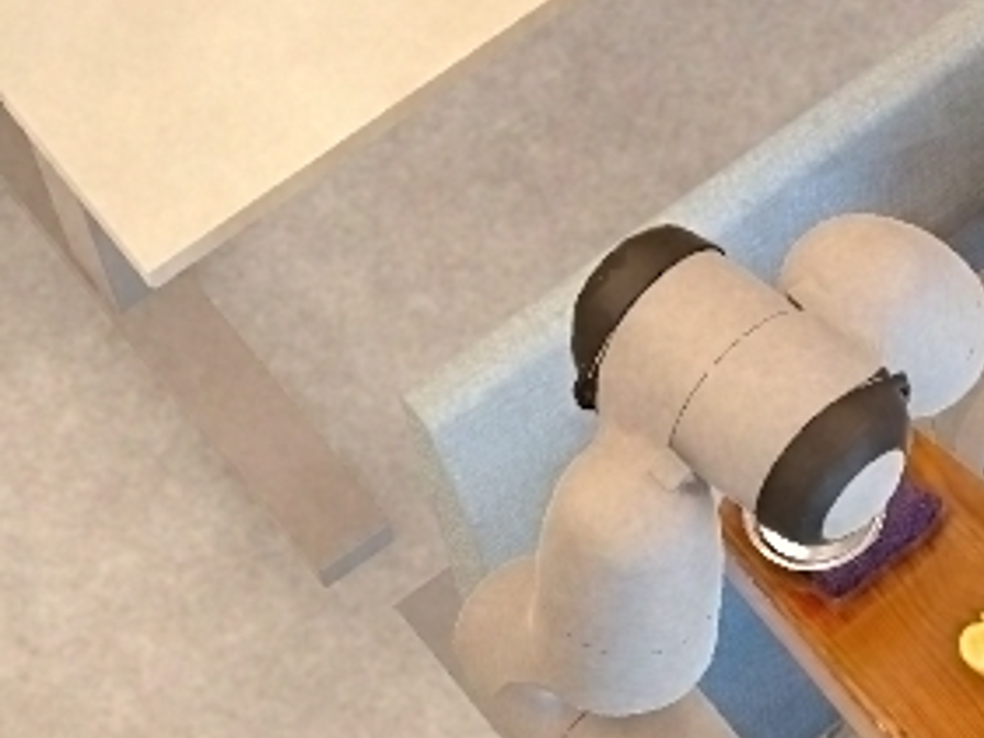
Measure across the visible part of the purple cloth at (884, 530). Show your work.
Real size ~ 9.9 cm
Endpoints: (820, 591), (925, 493)
Size in the image = sqrt((925 - 820)**2 + (591 - 493)**2) = 144 px
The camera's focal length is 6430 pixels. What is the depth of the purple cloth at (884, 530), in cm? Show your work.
Depth = focal length * real size / size in the image = 6430 * 9.9 / 144 = 442.1 cm
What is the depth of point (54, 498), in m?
5.189
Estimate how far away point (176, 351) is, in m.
5.199
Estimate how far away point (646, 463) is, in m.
3.695
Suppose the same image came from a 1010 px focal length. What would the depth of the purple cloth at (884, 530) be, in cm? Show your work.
Depth = focal length * real size / size in the image = 1010 * 9.9 / 144 = 69.4 cm
